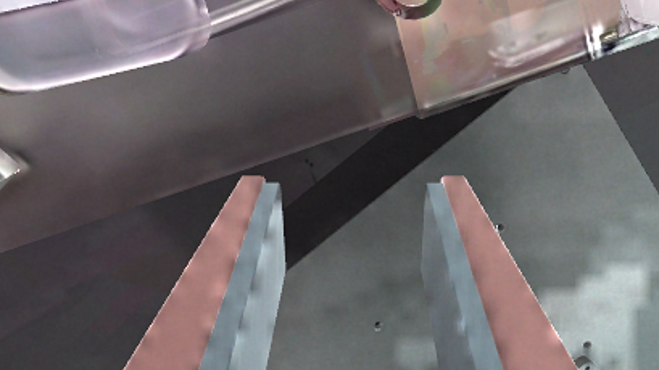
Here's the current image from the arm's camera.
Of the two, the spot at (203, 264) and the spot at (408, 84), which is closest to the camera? The spot at (203, 264).
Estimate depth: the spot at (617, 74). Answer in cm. 106 centimeters.
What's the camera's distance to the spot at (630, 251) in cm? 70 centimeters.
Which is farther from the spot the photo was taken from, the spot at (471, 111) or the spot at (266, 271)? The spot at (471, 111).
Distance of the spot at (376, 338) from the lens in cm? 68 centimeters.
